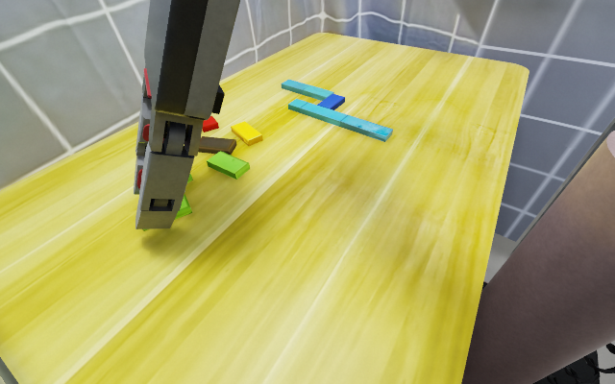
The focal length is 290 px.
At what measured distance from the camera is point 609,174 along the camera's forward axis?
302 millimetres

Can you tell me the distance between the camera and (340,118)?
0.522m

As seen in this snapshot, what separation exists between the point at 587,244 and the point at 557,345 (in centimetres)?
18.8

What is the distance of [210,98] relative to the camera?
9.04 inches

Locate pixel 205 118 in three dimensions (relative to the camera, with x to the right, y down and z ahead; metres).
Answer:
(-0.084, -0.061, 0.241)

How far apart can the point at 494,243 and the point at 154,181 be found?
54.02 inches

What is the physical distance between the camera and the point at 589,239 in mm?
327

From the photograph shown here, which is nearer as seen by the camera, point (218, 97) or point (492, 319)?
point (218, 97)

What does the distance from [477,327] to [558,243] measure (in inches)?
10.25

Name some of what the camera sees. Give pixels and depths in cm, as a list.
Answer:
- yellow block (249, 133): 48.7 cm
- dark blue flat block (334, 104): 56.2 cm
- long light blue block (346, 122): 51.2 cm
- long green block (232, 167): 42.2 cm

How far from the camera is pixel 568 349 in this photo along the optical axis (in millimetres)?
418

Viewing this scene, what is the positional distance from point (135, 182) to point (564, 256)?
1.736 feet

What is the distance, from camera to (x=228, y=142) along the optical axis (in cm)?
46.9

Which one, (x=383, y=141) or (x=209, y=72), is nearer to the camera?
(x=209, y=72)

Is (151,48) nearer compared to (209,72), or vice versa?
(209,72)

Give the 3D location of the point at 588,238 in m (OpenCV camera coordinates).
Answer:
(0.316, 0.052, 0.328)

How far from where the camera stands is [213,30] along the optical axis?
20.1cm

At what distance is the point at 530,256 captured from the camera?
41.1 cm
